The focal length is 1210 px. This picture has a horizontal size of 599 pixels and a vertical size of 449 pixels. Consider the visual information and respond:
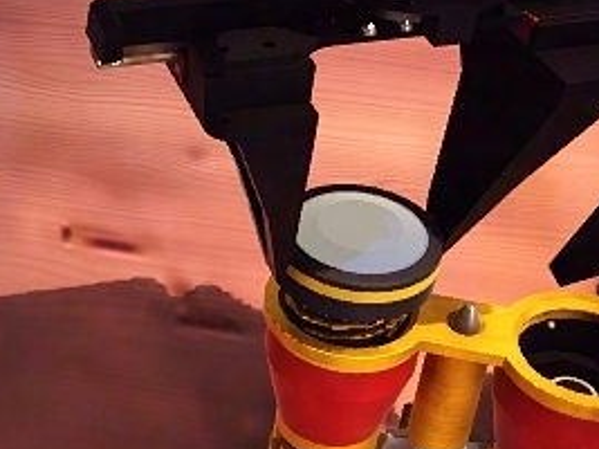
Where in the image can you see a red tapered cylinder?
(559,447)

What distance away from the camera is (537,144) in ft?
1.155

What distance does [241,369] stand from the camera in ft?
1.670

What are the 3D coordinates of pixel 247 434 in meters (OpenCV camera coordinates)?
(-0.020, 0.083, 0.479)

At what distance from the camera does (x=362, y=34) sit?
12.48 inches

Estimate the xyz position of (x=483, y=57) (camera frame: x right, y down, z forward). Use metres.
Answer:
(0.052, -0.048, 0.368)

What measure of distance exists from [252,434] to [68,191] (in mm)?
182

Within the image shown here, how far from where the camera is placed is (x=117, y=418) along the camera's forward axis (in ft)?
1.566

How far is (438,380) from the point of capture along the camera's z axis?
1.307ft

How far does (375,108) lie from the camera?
2.263ft

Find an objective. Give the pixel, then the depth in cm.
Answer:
(398,257), 37.1 cm

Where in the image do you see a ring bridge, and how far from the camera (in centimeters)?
[494, 349], 38.6 centimeters

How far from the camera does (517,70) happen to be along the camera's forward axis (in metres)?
0.354

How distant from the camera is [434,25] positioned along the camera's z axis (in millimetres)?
312

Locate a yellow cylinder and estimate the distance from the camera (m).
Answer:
(429, 425), 0.409 m
